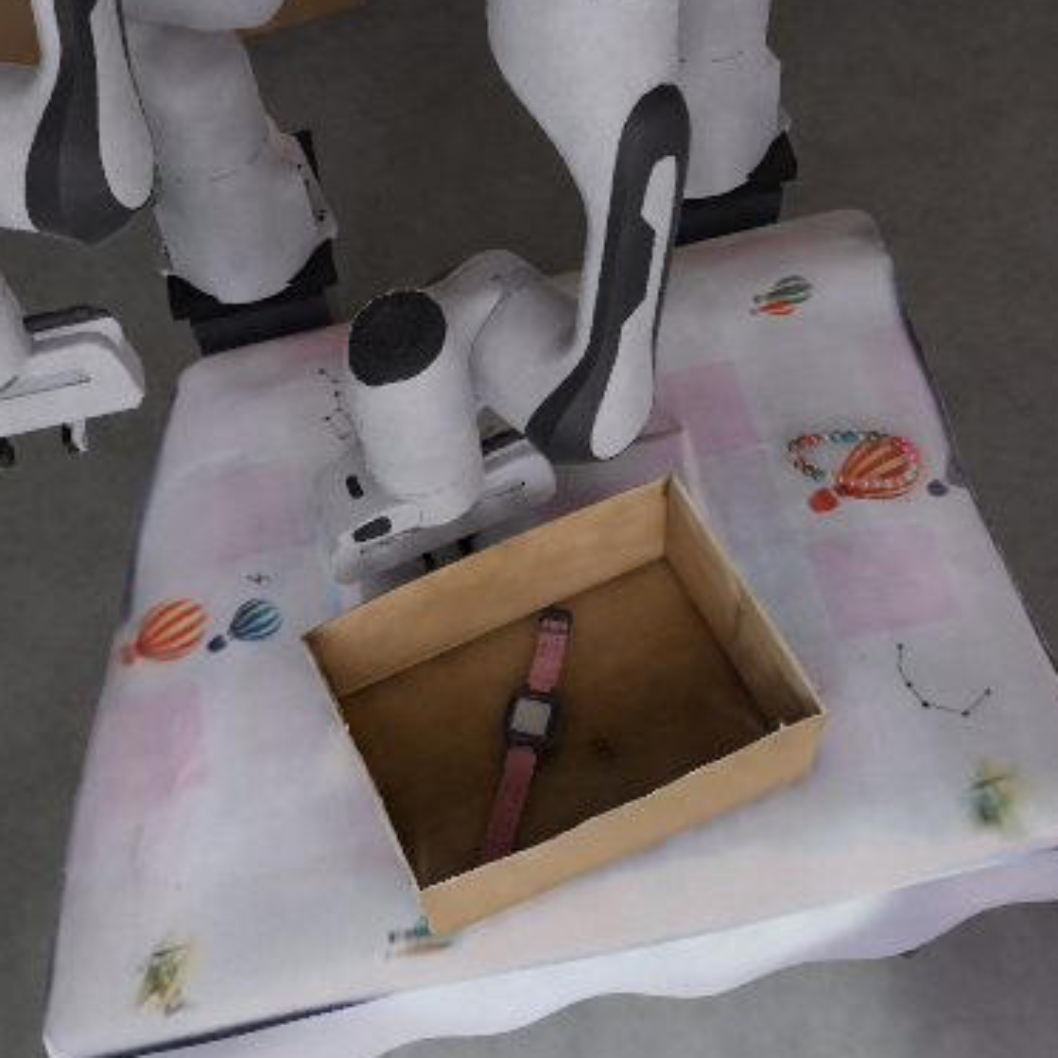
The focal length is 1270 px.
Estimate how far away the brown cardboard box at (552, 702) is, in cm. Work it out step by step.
Real size: about 34.0 cm
Opposite edges: (369, 785), (762, 608)
Size in the image = sqrt((762 - 369)^2 + (785 - 608)^2) = 431 px
Depth = focal length * real size / size in the image = 1270 * 34.0 / 431 = 100.2 cm
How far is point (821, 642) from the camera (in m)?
1.03
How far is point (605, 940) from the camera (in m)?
0.96
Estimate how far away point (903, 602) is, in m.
1.04
